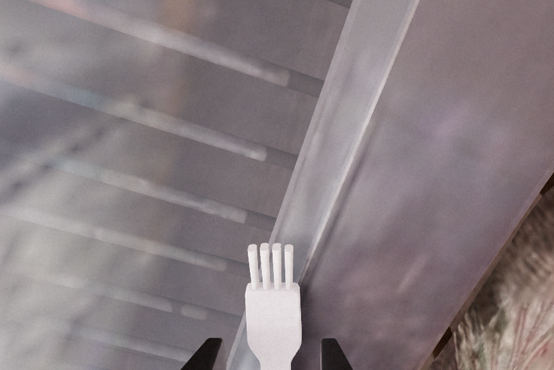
Vertical offset of the spot at column 490, row 162 w.r.t. gripper axis, gripper frame. Use a full sentence.
Answer: In the gripper frame, the vertical correction needed to align with the spot at column 490, row 162 is 5.2 centimetres up.
Find the depth of the spot at column 378, row 365. Use a full sentence.
Answer: Seen from the camera, the spot at column 378, row 365 lies at a depth of 13.3 centimetres.
How far is it, along the gripper's heading, from the fingertips to the spot at column 490, row 162? Use a full sentence.
Answer: Counting only the direction the gripper points, the spot at column 490, row 162 is ahead of the jaw tips by 0.9 centimetres.
Is the spot at column 490, row 162 sitting left or right of the fingertips? Use a full sentence.
Answer: To reach the spot at column 490, row 162, the hand has to go right.
Exercise: find the lateral displacement from the fingertips to the spot at column 378, row 365. Use a full sentence.
Answer: The lateral move that lines the hand up with the spot at column 378, row 365 is 3.2 centimetres to the right.
Say whether I should move up or down, in my camera's view, to point at the spot at column 378, row 365. Use a full sentence.
Answer: For the fingers to point right at the spot at column 378, row 365, the wrist-cam view says move down.
